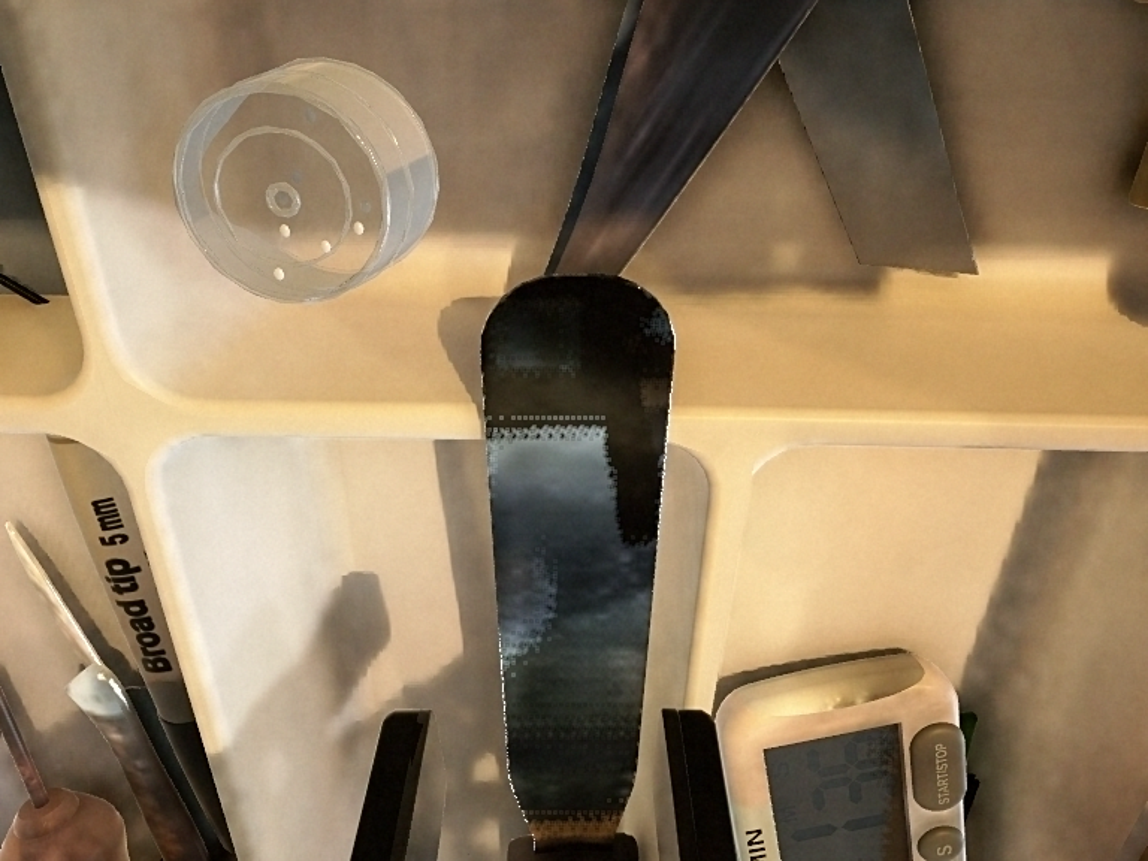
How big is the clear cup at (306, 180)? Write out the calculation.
Real size ≈ 4.3 cm
Edge pixels: (190, 234), (424, 126)
Size in the image = √((424 - 190)² + (234 - 126)²) = 258 px
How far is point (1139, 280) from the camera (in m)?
0.142
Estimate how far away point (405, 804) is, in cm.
9.0
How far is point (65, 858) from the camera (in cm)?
19.1
